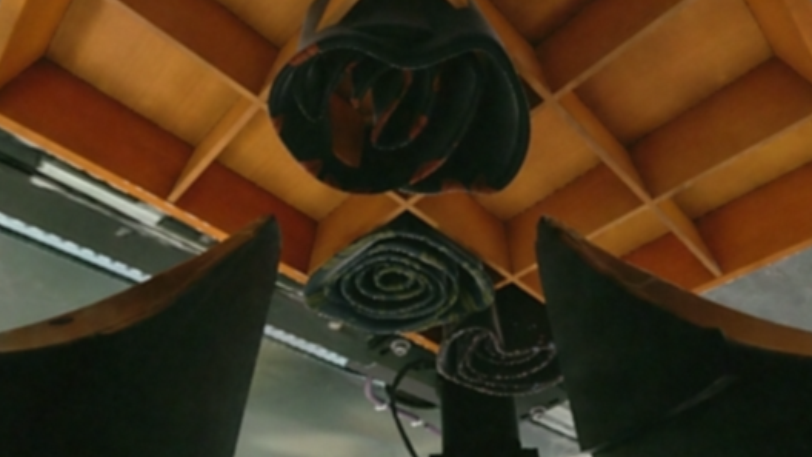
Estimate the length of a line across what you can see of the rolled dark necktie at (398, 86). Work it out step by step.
Actual size ≈ 8.8 cm
Edges: (271, 86), (522, 86)
Size in pixels = 522 - 271 = 251 px
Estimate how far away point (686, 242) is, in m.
0.25
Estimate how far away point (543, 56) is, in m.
0.21
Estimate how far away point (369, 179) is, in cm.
21.5
